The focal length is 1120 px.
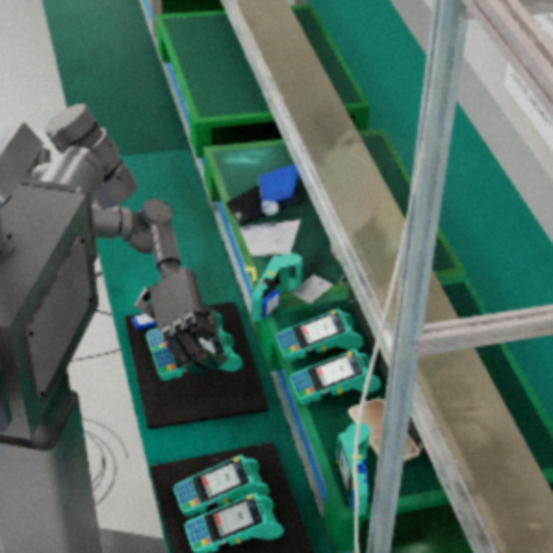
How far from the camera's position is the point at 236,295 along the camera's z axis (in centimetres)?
264.0

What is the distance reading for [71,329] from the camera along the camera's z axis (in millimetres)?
1772

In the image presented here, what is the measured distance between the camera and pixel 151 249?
7.880ft

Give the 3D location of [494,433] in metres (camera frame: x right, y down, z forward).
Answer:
(0.406, 0.291, 2.043)

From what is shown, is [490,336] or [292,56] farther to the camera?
[292,56]

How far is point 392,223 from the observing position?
2537 mm

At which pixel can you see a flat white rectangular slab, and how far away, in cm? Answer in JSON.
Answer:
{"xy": [282, 234], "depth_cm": 263.4}

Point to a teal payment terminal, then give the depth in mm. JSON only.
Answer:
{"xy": [223, 479], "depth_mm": 2134}

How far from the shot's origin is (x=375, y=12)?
12.340 feet

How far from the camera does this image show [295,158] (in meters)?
2.78

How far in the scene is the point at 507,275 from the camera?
2724mm

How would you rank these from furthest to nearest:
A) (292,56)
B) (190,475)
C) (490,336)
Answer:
(292,56) → (190,475) → (490,336)

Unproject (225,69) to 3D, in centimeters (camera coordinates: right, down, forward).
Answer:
(-13.8, -57.2, 321.5)

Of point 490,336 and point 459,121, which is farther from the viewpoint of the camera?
point 459,121

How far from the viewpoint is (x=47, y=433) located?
1817 mm

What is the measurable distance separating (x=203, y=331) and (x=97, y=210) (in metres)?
0.33

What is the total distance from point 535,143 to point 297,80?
1275mm

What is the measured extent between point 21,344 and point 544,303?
1.46 m

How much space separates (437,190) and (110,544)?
4.681 feet
